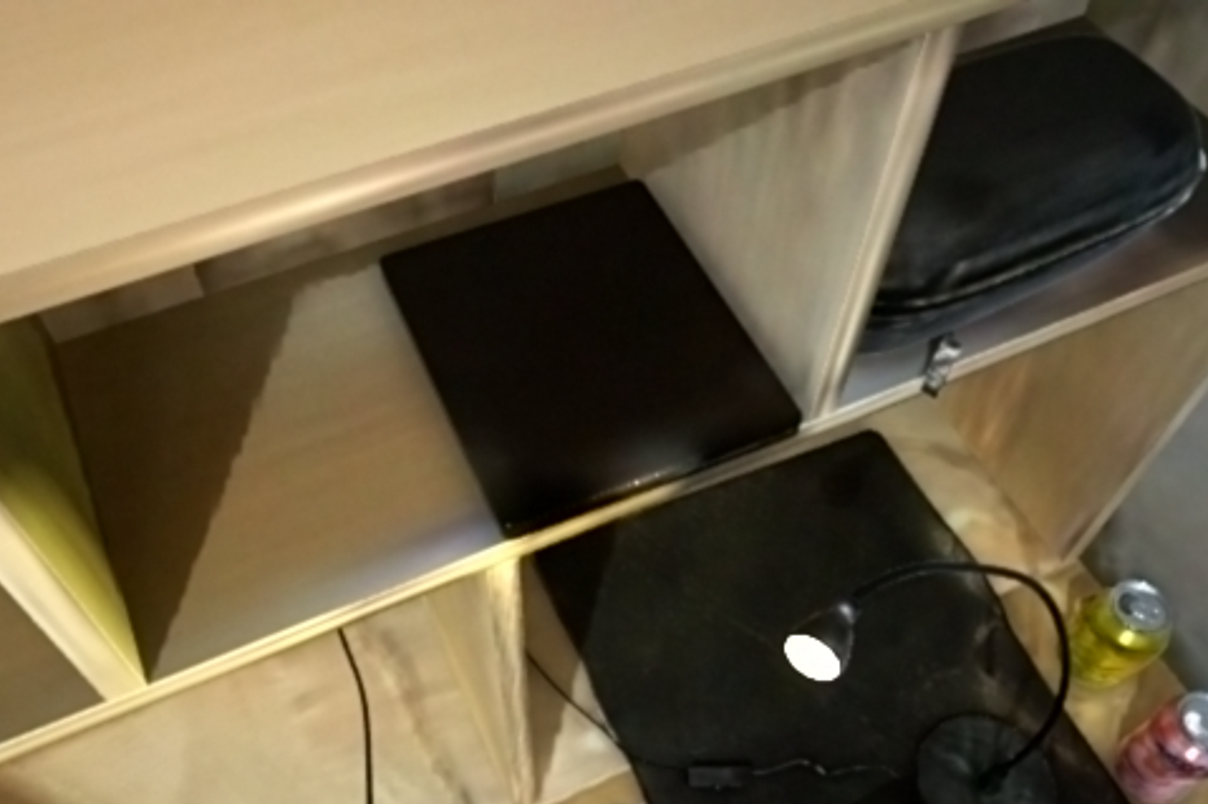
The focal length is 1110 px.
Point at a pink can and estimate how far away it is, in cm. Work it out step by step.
Pixel: (1178, 729)
Opposite edges: (1155, 713), (1202, 779)
Size in pixels = √((1202 - 1155)² + (779 - 713)²) = 81 px
Real size ≈ 7.2 cm
Depth = focal length · real size / size in pixels = 1110 · 7.2 / 81 = 98.7 cm
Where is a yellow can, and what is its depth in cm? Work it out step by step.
Pixel: (1131, 626)
Opposite edges: (1102, 589), (1133, 672)
Size in pixels = √((1133 - 1102)² + (672 - 589)²) = 89 px
Real size ≈ 8.4 cm
Depth = focal length · real size / size in pixels = 1110 · 8.4 / 89 = 104.8 cm
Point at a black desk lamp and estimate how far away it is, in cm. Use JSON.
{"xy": [1012, 787], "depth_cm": 98.0}
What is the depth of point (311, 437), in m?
0.627
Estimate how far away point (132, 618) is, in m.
0.564
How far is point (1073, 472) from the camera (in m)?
1.047
